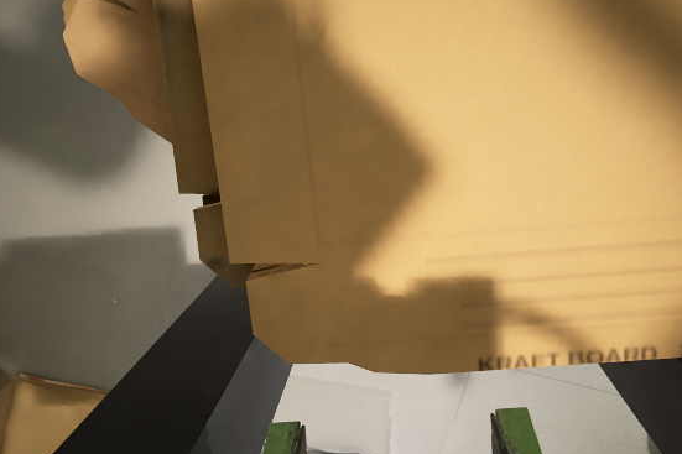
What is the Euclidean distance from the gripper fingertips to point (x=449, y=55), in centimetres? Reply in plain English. From the fingertips, the distance to point (x=449, y=55) comes to 10.4 centimeters.
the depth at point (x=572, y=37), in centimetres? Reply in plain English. The camera sees point (x=572, y=37) at a depth of 17.5 centimeters.
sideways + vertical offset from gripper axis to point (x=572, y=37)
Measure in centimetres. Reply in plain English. To face point (x=572, y=37) head-on, the hand should translate 4.8 centimeters to the right and 9.4 centimeters up.
